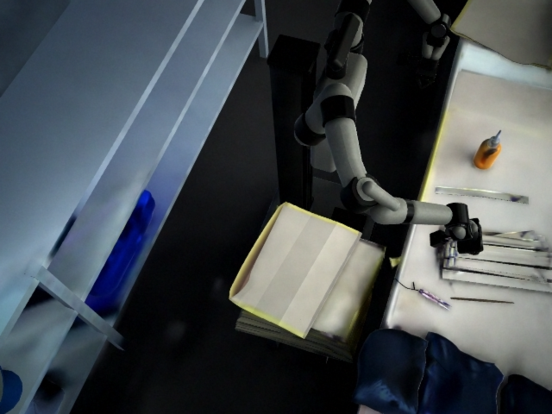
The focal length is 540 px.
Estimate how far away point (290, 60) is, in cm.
151.3
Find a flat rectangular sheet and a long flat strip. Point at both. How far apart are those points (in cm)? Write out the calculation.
Flat rectangular sheet: at (289, 267), depth ~ 182.6 cm
Long flat strip: at (486, 256), depth ~ 170.1 cm
Offset across the image ~ 61.4 cm
Depth offset = 182.6 - 170.1 = 12.5 cm
Distance = sqrt(offset across the image**2 + depth offset**2) = sqrt(61.4**2 + 12.5**2) = 62.7 cm
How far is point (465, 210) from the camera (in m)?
1.419
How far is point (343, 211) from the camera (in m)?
2.432
